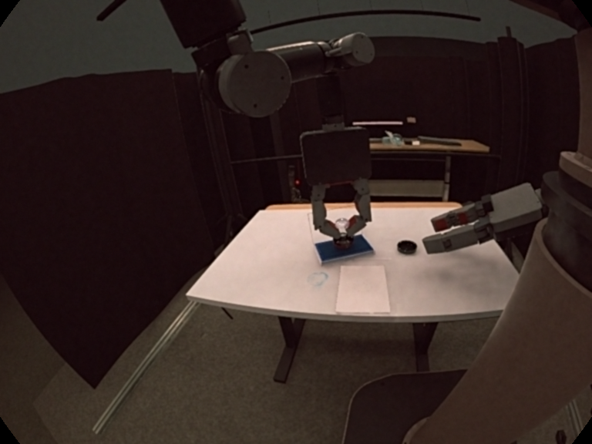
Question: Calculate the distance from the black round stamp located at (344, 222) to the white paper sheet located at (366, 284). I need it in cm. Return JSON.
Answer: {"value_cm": 15.8}

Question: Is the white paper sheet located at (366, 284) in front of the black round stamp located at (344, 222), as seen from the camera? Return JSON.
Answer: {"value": true}

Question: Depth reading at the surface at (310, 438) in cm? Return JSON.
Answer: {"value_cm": 61.8}

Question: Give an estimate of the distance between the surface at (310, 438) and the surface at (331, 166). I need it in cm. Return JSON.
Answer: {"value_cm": 88.1}

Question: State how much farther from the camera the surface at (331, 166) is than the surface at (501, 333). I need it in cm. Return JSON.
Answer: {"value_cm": 33.1}

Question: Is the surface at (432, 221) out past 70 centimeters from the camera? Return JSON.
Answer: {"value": false}

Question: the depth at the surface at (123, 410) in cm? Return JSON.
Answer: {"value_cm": 67.3}

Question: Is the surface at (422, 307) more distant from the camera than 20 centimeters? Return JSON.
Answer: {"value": true}

